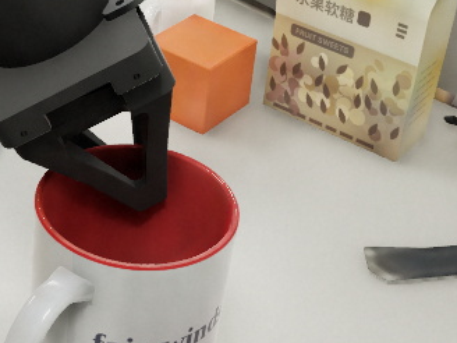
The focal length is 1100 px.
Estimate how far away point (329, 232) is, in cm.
60.8
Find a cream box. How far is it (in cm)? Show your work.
Position in the image: (375, 45)
Edges: (274, 20), (438, 76)
Apparent size = √((438 − 274)² + (76 − 20)²) = 173 px
True size ≈ 10.5 cm
Depth = focal length × true size / apparent size = 1100 × 10.5 / 173 = 66.8 cm
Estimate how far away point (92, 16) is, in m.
0.405
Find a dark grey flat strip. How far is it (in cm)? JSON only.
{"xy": [397, 262], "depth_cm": 58.6}
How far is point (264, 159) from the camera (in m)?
0.663
